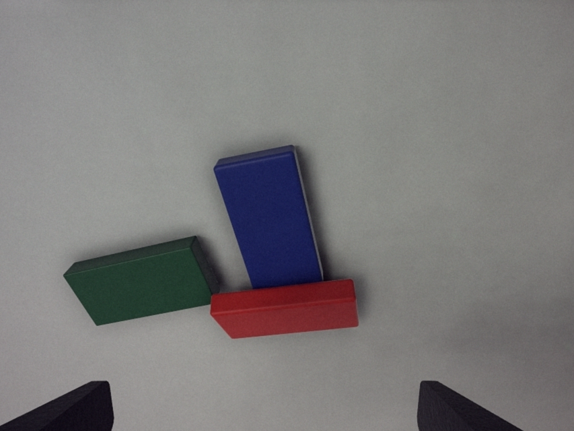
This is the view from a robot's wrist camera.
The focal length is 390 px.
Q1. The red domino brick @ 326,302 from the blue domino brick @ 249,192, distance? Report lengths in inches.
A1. roughly 1.5 inches

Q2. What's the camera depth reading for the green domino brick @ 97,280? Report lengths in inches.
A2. The green domino brick @ 97,280 sits about 4.7 inches away.

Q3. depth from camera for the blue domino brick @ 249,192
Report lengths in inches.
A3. About 4.0 inches from the camera.

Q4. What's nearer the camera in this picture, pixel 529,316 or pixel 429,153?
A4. Looks like pixel 429,153.

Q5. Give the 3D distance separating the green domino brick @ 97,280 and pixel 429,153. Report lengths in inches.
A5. Around 4.0 inches, point to point.

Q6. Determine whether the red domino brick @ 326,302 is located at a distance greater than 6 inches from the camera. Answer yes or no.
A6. no

